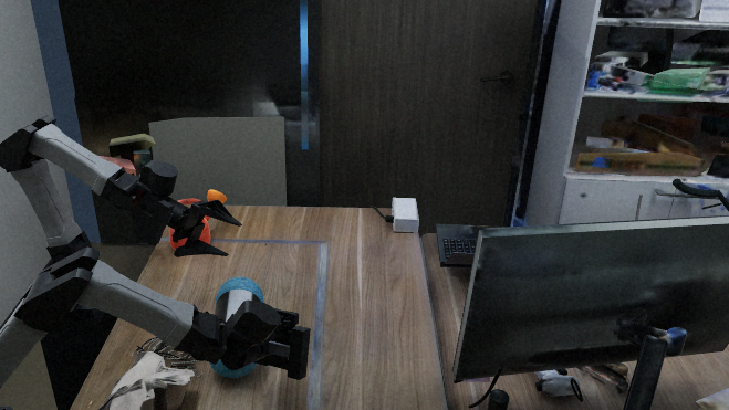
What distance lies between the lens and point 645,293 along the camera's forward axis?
1263 millimetres

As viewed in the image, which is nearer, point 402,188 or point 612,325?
point 612,325

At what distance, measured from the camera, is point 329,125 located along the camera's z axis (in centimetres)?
320.9

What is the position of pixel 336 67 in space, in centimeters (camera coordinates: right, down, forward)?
(-12.7, -63.2, 308.0)

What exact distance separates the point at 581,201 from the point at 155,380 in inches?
84.75

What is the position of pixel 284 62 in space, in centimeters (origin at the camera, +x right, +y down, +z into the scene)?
(-36.2, -64.9, 304.2)

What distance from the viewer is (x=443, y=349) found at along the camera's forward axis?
1585 millimetres

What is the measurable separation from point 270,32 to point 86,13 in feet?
2.63

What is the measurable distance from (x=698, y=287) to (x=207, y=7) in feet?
7.71

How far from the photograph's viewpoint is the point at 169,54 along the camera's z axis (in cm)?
301.7

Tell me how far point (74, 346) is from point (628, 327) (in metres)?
1.26

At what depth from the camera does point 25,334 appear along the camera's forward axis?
1.06 meters

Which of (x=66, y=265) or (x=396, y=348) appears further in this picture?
(x=396, y=348)

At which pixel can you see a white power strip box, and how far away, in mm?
[406,213], 1944 mm

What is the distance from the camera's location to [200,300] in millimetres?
1617

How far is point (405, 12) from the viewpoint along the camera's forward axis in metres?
2.97

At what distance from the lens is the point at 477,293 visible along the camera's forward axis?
123.2 centimetres

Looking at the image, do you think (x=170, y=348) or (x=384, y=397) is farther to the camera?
(x=170, y=348)
